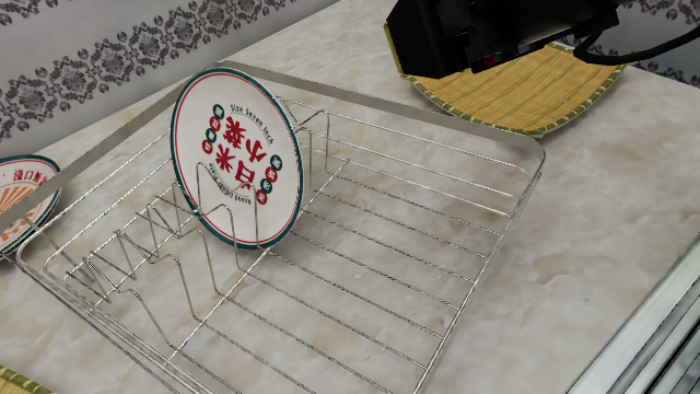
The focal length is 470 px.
Measure how far the point at (539, 7) and the silver wire dish rack at (57, 184) are from each other. Measure in cm.
44.7 cm
Tell me how far into the scene the silver wire dish rack at (57, 184) sits, measured from the camera. Measure in cm.
45.8 cm
Is the point at (625, 245) less than 100 cm out from the lens?
Yep
Tell me how far into the scene the point at (365, 368) sits, measured from the camera. Measure in cm.
39.9 cm
Is the point at (476, 355) farther from the camera than the point at (106, 41)?
Nope
Which one is farther, camera-wise: the point at (558, 26) or the point at (9, 306)?
The point at (9, 306)
Where along the depth axis is the point at (539, 7), counting from the camera? Measure in cm.
24.1 cm
